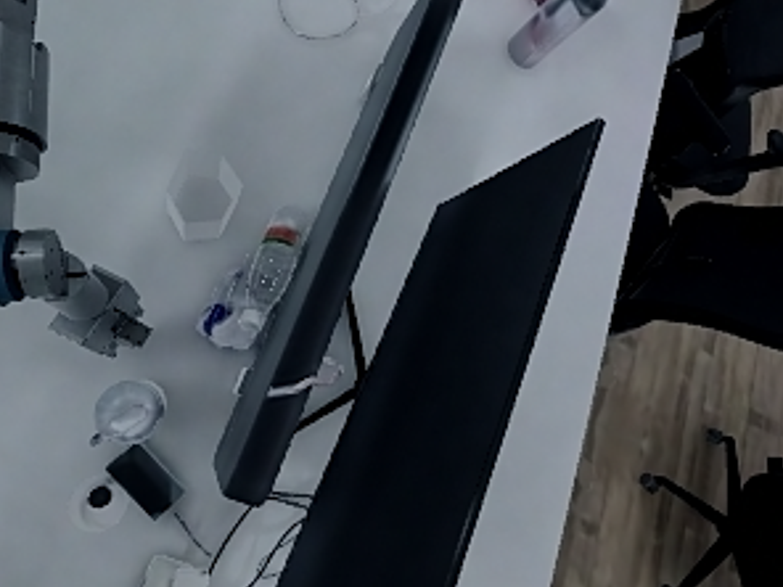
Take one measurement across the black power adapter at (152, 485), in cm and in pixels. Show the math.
Physical size ≈ 9.8 cm
Endpoints: (121, 454), (171, 504)
Apparent size = √((171 - 121)² + (504 - 454)²) = 71 px
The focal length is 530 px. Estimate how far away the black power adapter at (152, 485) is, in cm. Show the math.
Distance = focal length × physical size / apparent size = 530 × 9.8 / 71 = 73.2 cm
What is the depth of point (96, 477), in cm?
73.9
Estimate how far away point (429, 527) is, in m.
0.467
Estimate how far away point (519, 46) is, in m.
1.103
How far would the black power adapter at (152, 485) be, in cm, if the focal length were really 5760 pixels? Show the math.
Distance = focal length × physical size / apparent size = 5760 × 9.8 / 71 = 795.0 cm
